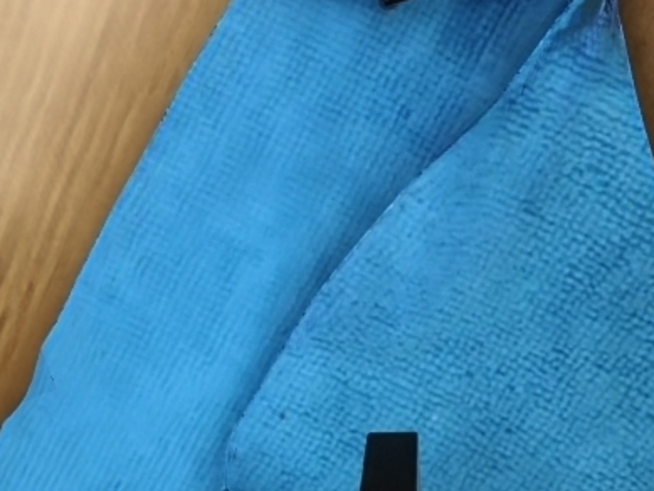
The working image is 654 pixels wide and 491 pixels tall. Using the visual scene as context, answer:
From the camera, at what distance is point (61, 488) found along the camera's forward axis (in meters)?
0.27

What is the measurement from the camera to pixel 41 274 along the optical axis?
26.6cm

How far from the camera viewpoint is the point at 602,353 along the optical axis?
0.825ft

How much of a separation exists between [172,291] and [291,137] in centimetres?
4.5

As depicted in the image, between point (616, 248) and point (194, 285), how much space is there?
9.4 cm

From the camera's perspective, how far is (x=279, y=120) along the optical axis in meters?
0.25

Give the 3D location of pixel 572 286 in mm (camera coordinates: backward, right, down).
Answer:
(-248, 54, 9)

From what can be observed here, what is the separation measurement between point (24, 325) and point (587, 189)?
0.13m

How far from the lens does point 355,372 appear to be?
0.850ft

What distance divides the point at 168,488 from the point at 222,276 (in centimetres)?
5.3

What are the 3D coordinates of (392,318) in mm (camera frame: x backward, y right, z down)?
(-251, 14, 16)

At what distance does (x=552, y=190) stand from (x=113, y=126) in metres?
0.10

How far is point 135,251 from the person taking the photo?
0.26m

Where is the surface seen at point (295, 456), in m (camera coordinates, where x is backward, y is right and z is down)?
(-0.266, -0.007, 0.049)

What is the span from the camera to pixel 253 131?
9.89 inches

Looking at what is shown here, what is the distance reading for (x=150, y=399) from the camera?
267mm

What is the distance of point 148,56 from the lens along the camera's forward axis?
0.825 ft
